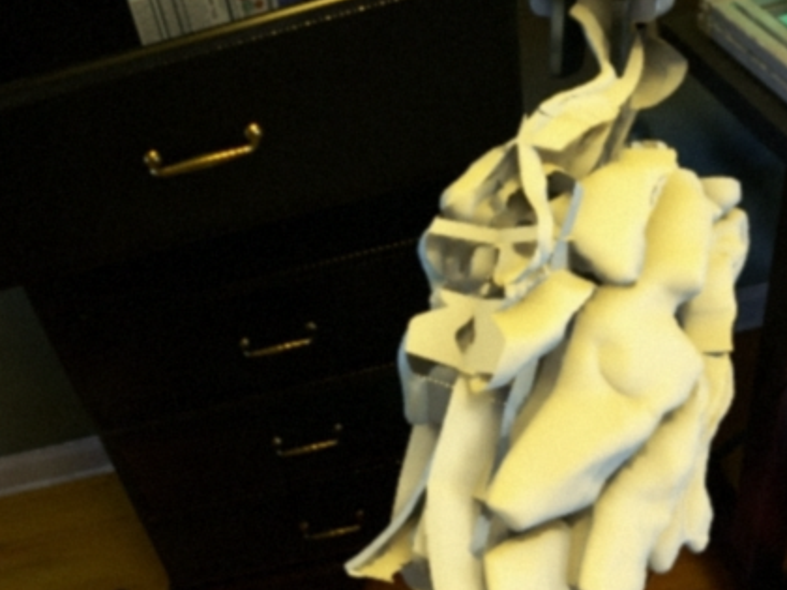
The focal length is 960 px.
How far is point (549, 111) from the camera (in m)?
0.416
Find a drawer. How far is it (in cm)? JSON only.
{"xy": [212, 538], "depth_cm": 162.9}
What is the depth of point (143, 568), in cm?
194.3
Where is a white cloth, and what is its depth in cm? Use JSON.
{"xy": [538, 401], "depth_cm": 42.4}
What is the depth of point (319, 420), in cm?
146.4
